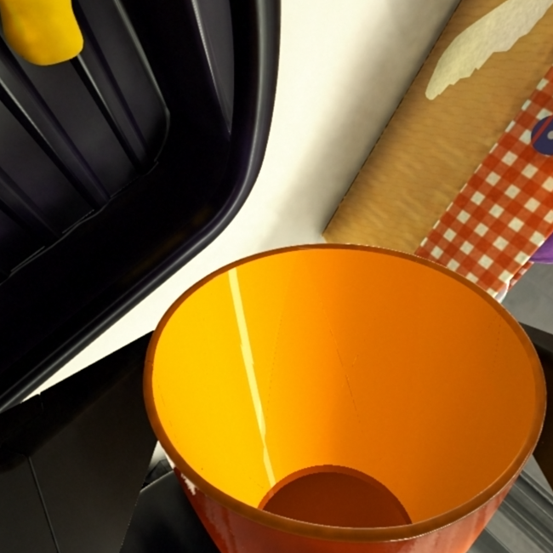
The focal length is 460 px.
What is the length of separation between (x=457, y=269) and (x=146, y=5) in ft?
0.571

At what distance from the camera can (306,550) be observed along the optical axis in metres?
0.064

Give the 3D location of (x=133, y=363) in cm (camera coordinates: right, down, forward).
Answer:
(-2.7, 1.6, 8.7)

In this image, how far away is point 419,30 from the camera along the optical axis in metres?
0.213

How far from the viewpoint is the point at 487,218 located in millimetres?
211

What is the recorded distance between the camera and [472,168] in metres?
0.216

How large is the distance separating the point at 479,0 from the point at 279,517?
9.45 inches

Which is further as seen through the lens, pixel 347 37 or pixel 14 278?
pixel 347 37

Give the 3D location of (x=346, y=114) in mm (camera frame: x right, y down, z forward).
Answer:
(33, -75, 215)

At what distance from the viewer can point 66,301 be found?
0.132 m

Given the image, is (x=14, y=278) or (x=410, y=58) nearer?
(x=14, y=278)

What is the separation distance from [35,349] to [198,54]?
0.287 ft

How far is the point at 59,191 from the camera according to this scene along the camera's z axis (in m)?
0.129

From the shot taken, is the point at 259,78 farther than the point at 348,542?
Yes

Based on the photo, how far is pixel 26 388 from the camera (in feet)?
0.416

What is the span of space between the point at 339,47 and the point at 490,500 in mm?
167

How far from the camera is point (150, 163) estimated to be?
145 millimetres
